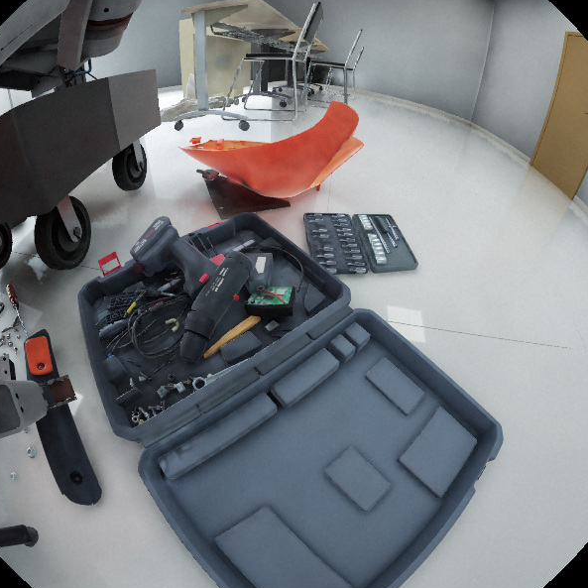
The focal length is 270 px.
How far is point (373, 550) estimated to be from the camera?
21.1 cm

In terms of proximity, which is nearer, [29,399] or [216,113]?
[29,399]

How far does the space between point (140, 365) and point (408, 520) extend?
1.441 ft

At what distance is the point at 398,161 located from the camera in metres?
1.09

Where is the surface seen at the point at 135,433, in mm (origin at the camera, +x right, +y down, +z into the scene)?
(-189, 169, 254)

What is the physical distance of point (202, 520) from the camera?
0.748 ft

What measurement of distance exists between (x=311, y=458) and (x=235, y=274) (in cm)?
28.2

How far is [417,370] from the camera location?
37.6 centimetres

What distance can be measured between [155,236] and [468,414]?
23.12 inches

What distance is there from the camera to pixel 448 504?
0.768ft

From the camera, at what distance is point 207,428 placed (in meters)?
0.29

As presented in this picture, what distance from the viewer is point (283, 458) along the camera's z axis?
0.29 m

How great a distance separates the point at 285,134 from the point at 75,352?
1.32 m

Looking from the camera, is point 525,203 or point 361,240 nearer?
point 361,240

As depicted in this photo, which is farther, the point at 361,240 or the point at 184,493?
the point at 361,240

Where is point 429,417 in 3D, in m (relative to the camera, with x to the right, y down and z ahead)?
(0.201, 0.183, 0.335)

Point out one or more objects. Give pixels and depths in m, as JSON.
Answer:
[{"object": "black side cover", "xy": [56, 435], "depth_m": 0.220}, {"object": "open socket set case", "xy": [350, 253], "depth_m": 0.562}, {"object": "orange body panel", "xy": [310, 150], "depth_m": 0.480}, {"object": "black cordless drill", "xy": [222, 284], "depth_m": 0.386}, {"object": "black cables", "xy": [125, 316], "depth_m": 0.395}, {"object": "green circuit board", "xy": [270, 300], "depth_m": 0.423}]

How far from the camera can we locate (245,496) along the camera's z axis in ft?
0.84
